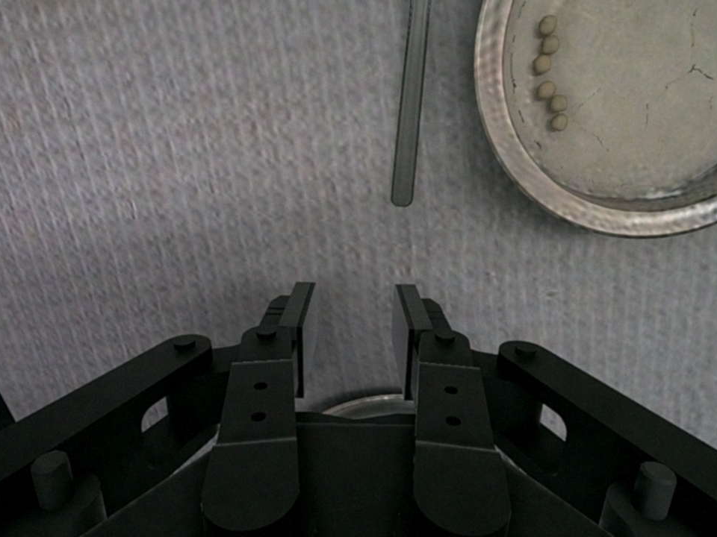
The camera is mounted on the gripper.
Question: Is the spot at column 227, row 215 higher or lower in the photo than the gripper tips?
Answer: higher

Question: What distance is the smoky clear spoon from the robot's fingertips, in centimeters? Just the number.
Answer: 9.5

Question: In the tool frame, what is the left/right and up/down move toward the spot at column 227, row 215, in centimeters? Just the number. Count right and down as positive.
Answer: (-5.9, -2.0)

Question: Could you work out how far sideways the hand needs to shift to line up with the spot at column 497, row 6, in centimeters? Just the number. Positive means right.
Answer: +4.7

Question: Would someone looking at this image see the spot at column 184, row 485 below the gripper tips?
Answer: yes

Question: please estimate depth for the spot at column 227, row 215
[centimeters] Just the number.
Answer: 21.2

